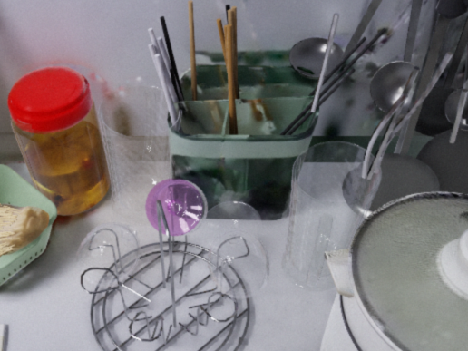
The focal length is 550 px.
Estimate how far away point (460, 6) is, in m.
0.424
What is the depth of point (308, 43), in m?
0.570
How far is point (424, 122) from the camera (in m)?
0.620
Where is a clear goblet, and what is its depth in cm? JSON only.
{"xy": [236, 277], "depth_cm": 49.9}
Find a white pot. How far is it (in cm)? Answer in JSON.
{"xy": [361, 323], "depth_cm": 38.5}
